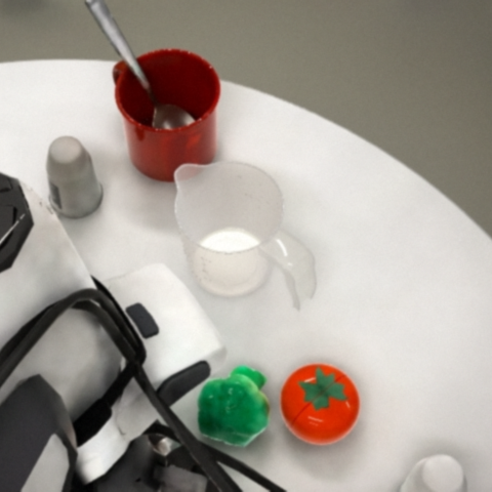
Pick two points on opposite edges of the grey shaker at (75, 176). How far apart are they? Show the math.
True size ≈ 4.1 cm
Endpoints: (47, 180), (96, 174)
Size in pixels = √((96 - 47)² + (180 - 174)²) = 49 px
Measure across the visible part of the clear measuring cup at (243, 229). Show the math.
True size ≈ 10.5 cm
Endpoints: (238, 161), (249, 293)
Size in pixels = √((249 - 238)² + (293 - 161)²) = 132 px
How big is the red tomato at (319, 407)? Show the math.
True size ≈ 5.8 cm
Endpoints: (319, 364), (319, 444)
Size in pixels = 444 - 364 = 80 px
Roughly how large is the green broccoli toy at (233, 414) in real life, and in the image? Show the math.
True size ≈ 5.6 cm
Endpoints: (232, 371), (235, 445)
Size in pixels = √((235 - 232)² + (445 - 371)²) = 74 px
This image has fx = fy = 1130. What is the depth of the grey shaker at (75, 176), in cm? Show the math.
Distance from the camera = focal length · true size / size in pixels = 1130 · 4.1 / 49 = 94.6 cm
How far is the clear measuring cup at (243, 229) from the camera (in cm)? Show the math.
Distance from the camera = focal length · true size / size in pixels = 1130 · 10.5 / 132 = 89.9 cm
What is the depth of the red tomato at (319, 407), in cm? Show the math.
Distance from the camera = focal length · true size / size in pixels = 1130 · 5.8 / 80 = 81.9 cm
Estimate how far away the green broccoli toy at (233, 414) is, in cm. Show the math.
Distance from the camera = focal length · true size / size in pixels = 1130 · 5.6 / 74 = 85.5 cm
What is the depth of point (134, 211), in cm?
95.6
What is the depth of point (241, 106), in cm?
100.1
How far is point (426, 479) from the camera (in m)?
0.745
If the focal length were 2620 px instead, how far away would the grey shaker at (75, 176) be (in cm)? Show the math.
Distance from the camera = focal length · true size / size in pixels = 2620 · 4.1 / 49 = 219.2 cm
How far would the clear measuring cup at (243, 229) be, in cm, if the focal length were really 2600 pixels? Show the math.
Distance from the camera = focal length · true size / size in pixels = 2600 · 10.5 / 132 = 206.8 cm
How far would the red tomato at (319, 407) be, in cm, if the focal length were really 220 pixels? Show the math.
Distance from the camera = focal length · true size / size in pixels = 220 · 5.8 / 80 = 15.9 cm
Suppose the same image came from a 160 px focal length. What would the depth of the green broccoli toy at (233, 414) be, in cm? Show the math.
Distance from the camera = focal length · true size / size in pixels = 160 · 5.6 / 74 = 12.1 cm
